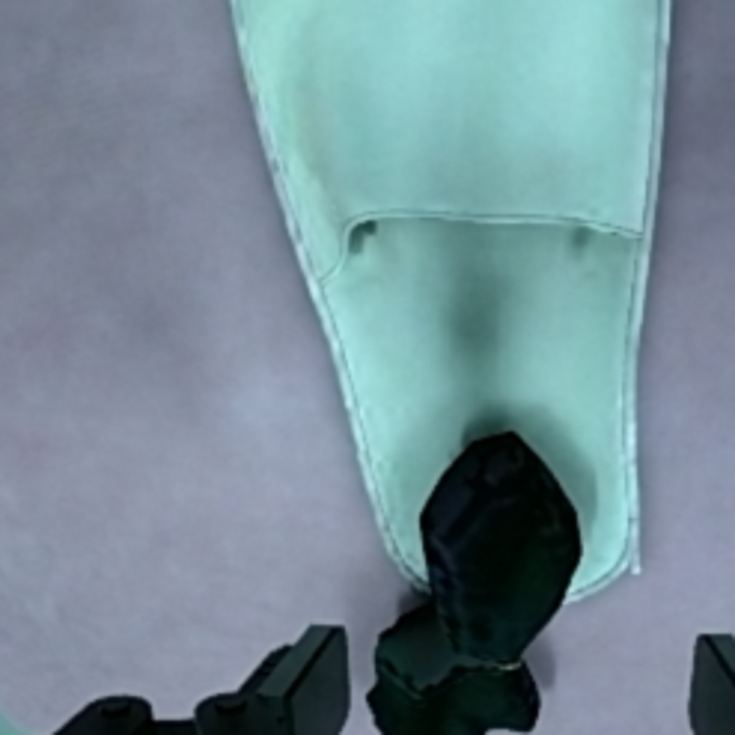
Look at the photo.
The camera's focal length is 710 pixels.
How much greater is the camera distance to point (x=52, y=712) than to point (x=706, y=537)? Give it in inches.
3.9 inches

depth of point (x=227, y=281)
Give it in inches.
8.1 inches

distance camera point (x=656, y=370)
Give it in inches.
7.6 inches

